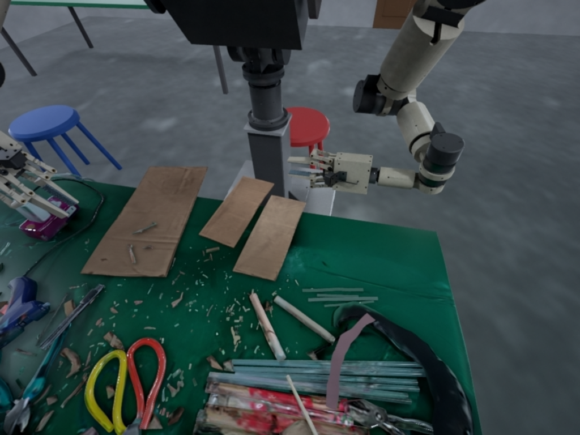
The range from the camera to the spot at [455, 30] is 18 inches.
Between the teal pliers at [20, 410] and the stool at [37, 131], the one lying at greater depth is the stool.
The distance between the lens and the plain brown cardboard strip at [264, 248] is 23 inches.
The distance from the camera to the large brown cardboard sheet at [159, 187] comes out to 28 inches.
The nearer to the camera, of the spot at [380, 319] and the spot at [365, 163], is the spot at [380, 319].
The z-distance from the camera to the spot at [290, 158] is 26 inches.
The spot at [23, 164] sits 17 inches from the camera.
